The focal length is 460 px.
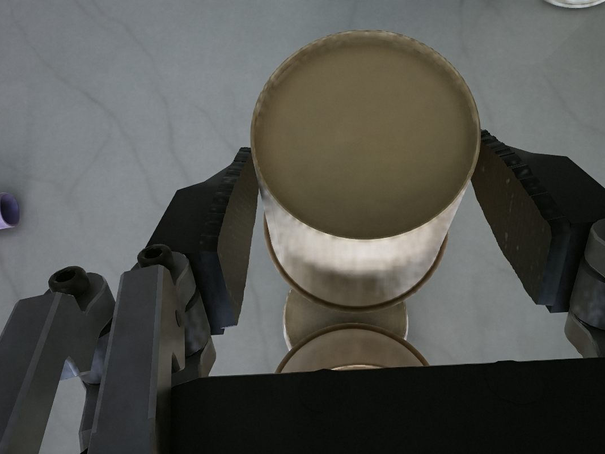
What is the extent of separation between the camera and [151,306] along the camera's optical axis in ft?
0.183

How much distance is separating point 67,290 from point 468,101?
3.52 inches

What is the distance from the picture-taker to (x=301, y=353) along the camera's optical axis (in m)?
0.165

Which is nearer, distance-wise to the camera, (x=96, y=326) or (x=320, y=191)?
(x=96, y=326)

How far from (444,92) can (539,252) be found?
0.044 m

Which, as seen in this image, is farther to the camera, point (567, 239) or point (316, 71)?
point (316, 71)

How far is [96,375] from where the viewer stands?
7.5cm

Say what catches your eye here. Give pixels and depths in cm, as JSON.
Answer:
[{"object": "brown cup", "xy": [386, 112], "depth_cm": 10.6}]

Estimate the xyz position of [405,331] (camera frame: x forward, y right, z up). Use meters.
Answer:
(0.190, 0.043, -0.044)

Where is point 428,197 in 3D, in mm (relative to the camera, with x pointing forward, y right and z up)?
(100, 28, 6)

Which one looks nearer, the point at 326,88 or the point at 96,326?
the point at 96,326

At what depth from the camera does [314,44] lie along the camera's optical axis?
10.8 centimetres

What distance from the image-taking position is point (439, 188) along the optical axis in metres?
0.101

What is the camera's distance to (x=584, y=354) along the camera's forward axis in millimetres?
77

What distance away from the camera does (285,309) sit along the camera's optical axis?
0.644 feet

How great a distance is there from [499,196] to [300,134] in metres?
0.047

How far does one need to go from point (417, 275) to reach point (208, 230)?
9.1 centimetres

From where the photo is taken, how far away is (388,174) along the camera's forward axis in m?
0.102
